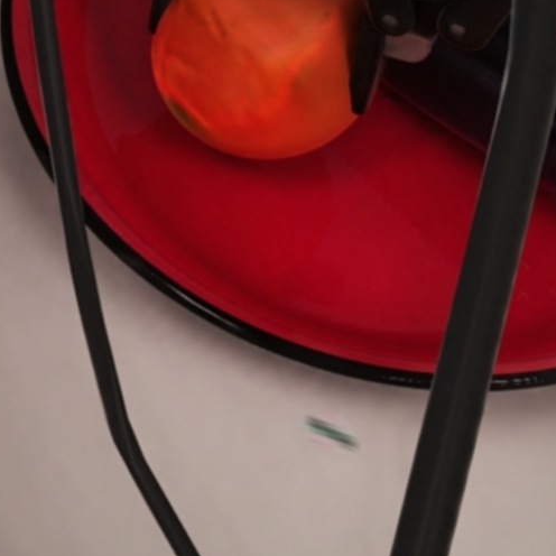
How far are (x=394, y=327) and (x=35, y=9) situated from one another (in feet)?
0.845

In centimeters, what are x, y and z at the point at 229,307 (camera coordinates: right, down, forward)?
(-1.3, 0.8, 53.6)

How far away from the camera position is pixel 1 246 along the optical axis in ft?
1.901

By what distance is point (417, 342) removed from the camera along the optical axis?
1.888 feet

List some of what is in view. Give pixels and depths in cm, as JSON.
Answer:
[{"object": "orange fruit", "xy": [288, 31], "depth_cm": 55.0}]

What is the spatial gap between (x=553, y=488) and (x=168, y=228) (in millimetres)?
131

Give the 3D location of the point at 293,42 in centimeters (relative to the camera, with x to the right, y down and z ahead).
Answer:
(0.4, -6.4, 55.0)

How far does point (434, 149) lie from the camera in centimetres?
62.0

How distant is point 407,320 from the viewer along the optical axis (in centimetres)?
58.2

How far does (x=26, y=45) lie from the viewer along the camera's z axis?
1.893 ft

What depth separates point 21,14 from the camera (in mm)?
583

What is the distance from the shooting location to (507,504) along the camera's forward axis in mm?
557

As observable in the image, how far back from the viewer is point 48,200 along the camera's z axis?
0.591 metres
